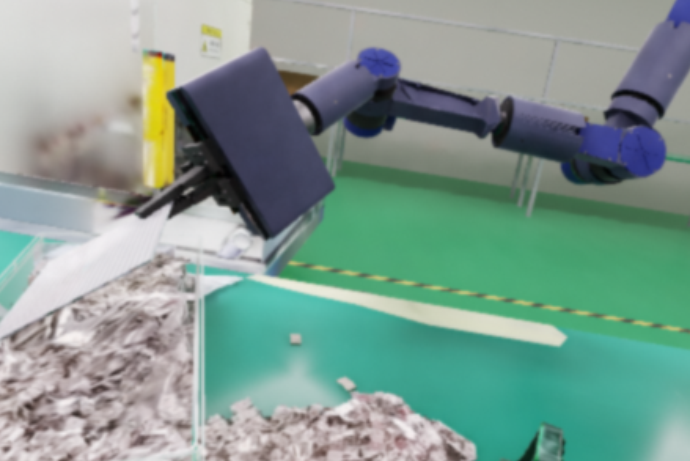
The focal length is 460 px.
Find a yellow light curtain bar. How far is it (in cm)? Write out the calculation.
Location: (153, 173)
Endpoints: (158, 52), (158, 188)
Span in the image = 188 − 52 = 136 px
True span ≈ 18.3 cm
Distance from the camera = focal length × true span ÷ span in the image = 460 × 18.3 ÷ 136 = 61.9 cm
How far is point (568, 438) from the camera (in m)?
0.382
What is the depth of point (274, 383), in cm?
39.5
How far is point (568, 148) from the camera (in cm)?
54.7
